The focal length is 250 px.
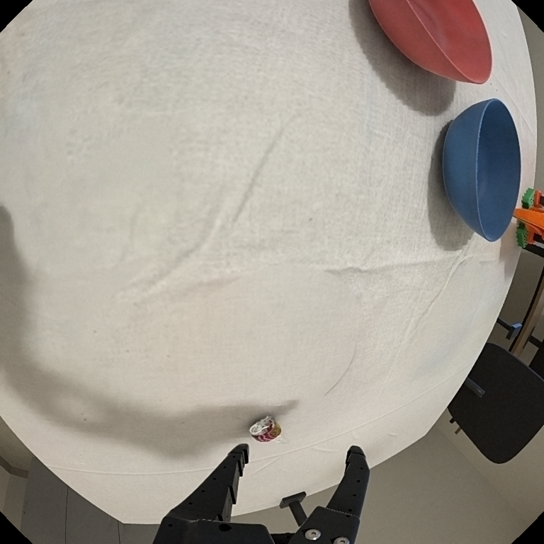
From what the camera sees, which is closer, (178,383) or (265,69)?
(265,69)

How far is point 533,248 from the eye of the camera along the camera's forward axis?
3.319 ft

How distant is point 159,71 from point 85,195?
7.2 cm

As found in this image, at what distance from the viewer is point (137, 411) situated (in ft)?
0.512

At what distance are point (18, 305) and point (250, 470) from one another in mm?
307

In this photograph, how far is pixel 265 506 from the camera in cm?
34.8

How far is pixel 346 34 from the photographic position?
102mm

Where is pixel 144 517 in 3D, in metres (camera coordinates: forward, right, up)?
(0.254, -0.234, -0.452)

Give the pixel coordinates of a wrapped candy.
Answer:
(265,430)

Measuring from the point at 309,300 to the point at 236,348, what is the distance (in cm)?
6.0

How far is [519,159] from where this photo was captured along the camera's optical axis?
0.472 ft

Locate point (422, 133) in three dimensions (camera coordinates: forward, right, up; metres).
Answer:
(0.148, 0.116, 0.107)

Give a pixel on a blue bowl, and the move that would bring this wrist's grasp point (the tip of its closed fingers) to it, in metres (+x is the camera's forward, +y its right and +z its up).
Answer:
(470, 138), offset (-0.006, 0.138, 0.196)

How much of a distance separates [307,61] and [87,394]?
0.267 meters

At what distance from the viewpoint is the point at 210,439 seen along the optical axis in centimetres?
19.6

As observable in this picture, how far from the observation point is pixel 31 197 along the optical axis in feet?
0.276

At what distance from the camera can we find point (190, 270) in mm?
132

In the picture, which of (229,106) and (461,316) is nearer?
(229,106)

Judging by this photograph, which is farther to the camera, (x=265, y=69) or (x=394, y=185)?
(x=394, y=185)
